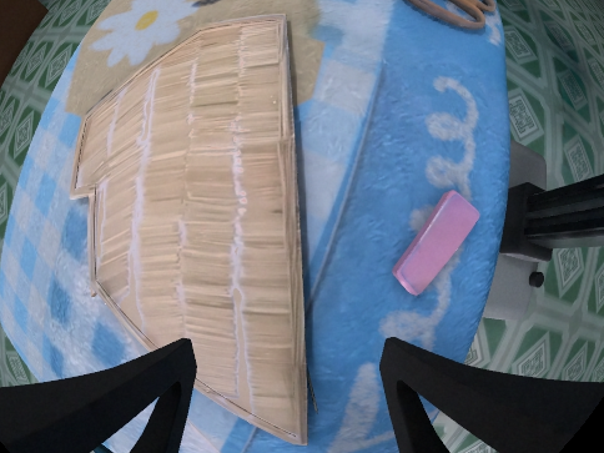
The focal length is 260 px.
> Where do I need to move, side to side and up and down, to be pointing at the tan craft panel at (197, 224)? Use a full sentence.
To face the tan craft panel at (197, 224) head-on, the hand should translate 0.05 m to the left and 0.02 m up.
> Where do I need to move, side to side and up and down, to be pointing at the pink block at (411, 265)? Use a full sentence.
To face the pink block at (411, 265) head-on, the hand should translate 0.07 m to the right and 0.00 m up.
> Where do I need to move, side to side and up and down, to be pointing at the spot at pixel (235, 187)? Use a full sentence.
To face the spot at pixel (235, 187) head-on, the hand should translate 0.03 m to the left and 0.04 m up.
